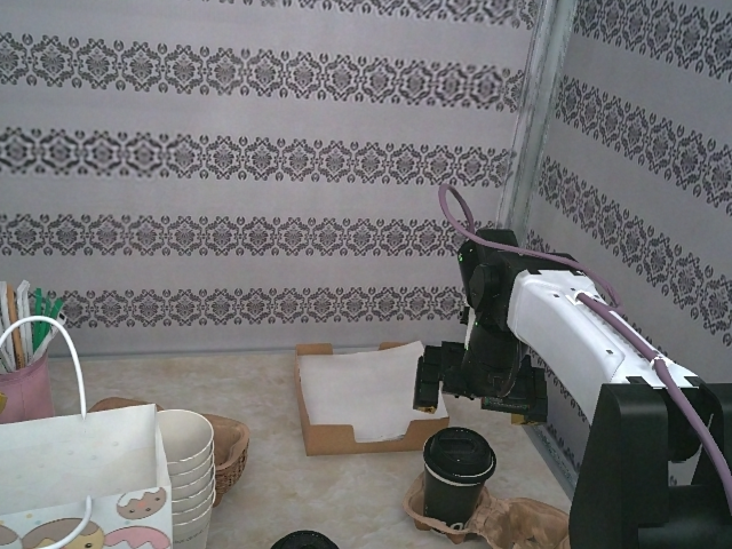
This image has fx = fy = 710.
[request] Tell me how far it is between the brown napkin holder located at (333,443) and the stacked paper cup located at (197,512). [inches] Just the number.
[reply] 11.5
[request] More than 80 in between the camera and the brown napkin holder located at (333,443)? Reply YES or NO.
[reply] NO
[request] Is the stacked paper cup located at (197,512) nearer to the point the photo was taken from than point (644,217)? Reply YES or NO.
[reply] YES
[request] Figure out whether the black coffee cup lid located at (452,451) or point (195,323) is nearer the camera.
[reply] black coffee cup lid located at (452,451)
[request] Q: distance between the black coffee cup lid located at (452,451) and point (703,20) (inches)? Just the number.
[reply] 23.2
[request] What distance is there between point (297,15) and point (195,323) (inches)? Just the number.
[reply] 21.1
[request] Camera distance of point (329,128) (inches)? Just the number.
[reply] 44.7
